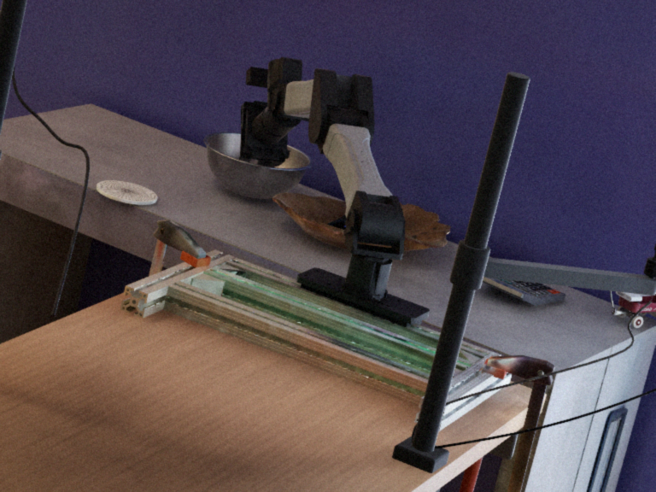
The distance between the camera and the surface at (609, 392) comes out to 4.19 m.
The distance between the camera and the white round coaster at (138, 194) comes out to 4.30 m.
The distance between the camera and the surface at (284, 286) comes out to 3.85 m.
